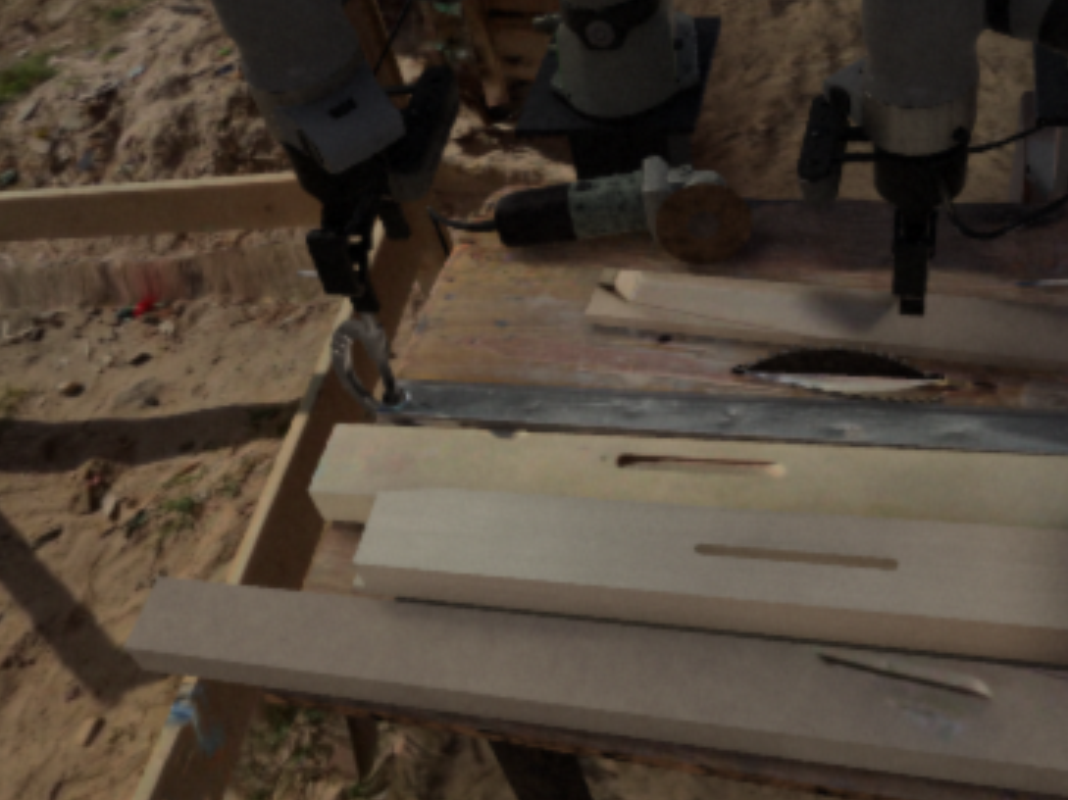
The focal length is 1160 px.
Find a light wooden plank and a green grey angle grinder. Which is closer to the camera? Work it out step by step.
Light wooden plank: at (742, 560), depth ≈ 88.7 cm
Green grey angle grinder: at (701, 201), depth ≈ 118.5 cm
Comparison: 88.7 < 118.5
Closer: light wooden plank
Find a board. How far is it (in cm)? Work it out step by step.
Position in the image: (554, 677)
Edge pixels: (679, 743), (694, 632)
Apparent size = √((694 − 679)² + (743 − 632)²) = 112 px
True size ≈ 8.3 cm
Distance = focal length × true size / apparent size = 1160 × 8.3 / 112 = 86.0 cm
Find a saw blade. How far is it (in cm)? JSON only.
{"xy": [845, 366], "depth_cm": 108.1}
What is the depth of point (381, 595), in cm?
104.4
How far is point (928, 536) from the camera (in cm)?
86.5
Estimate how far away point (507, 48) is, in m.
2.780
